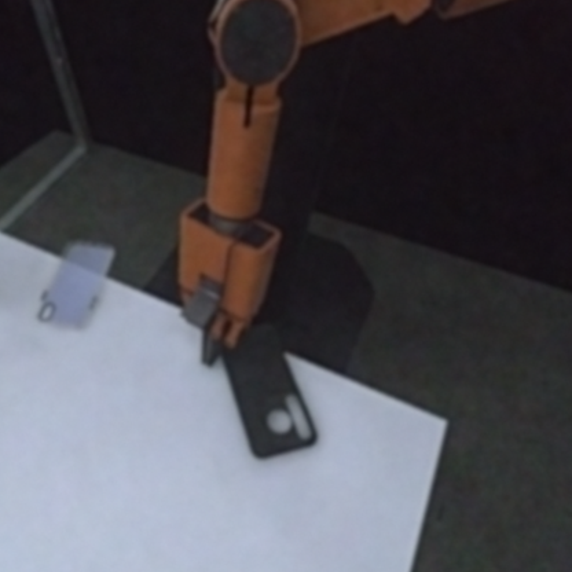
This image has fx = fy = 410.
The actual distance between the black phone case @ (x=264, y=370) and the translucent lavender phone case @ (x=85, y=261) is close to 0.31 metres.
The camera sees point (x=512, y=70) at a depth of 1.21 metres.
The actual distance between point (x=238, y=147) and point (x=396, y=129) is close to 1.19 metres.
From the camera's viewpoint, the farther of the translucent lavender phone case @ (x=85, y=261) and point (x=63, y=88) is point (x=63, y=88).
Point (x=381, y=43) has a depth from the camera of 1.24 metres.
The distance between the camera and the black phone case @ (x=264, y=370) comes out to 0.49 metres.
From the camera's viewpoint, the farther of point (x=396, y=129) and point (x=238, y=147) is point (x=396, y=129).
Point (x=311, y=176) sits 0.59 metres from the camera.
